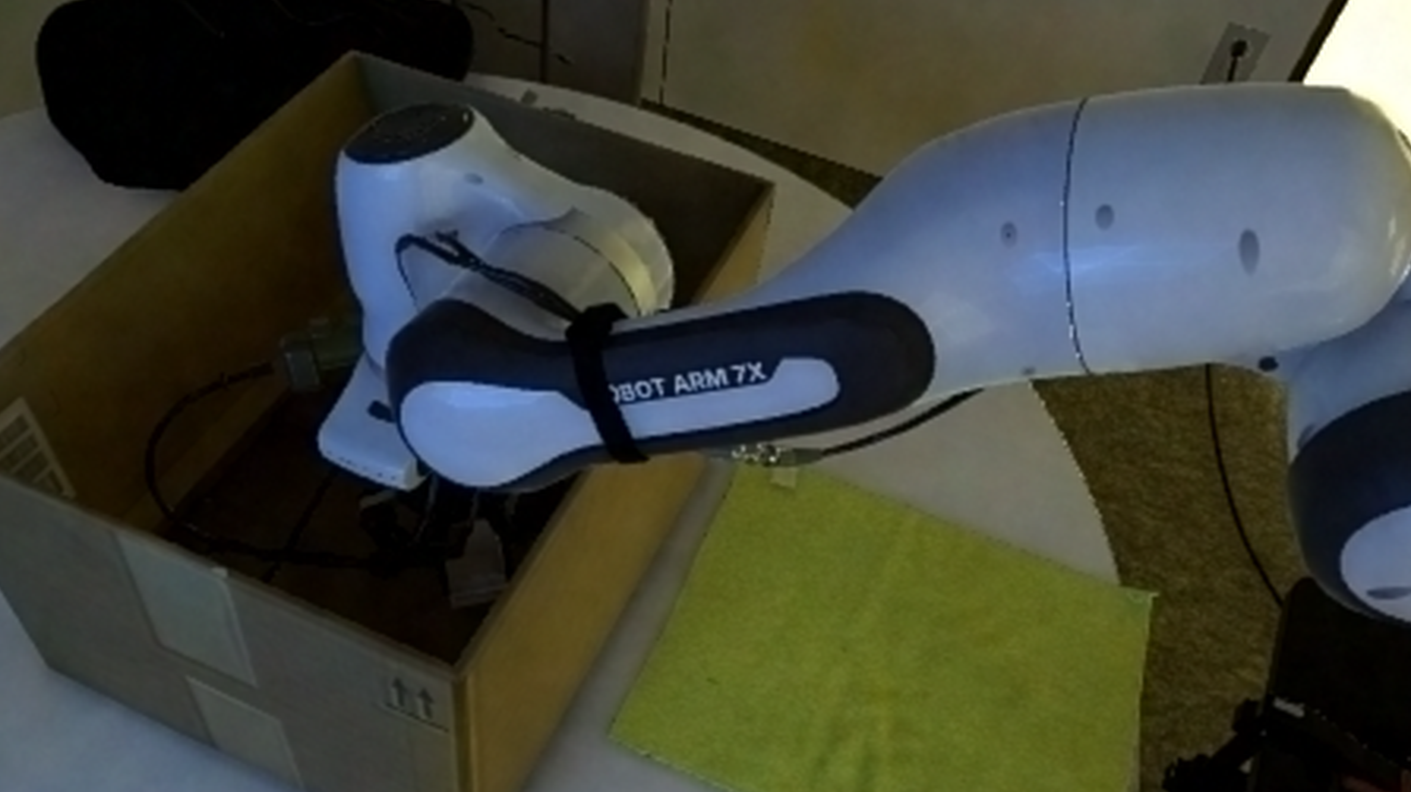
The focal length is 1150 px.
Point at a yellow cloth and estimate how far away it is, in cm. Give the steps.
Position in the image: (875, 632)
Opposite edges: (688, 577), (1129, 781)
Span in the image = √((1129 − 688)² + (781 − 577)²) = 486 px
Physical span ≈ 35.9 cm
Distance from the camera = focal length × physical span / span in the image = 1150 × 35.9 / 486 = 84.9 cm
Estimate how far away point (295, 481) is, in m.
0.966
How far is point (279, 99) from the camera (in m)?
1.181
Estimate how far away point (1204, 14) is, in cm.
198.0
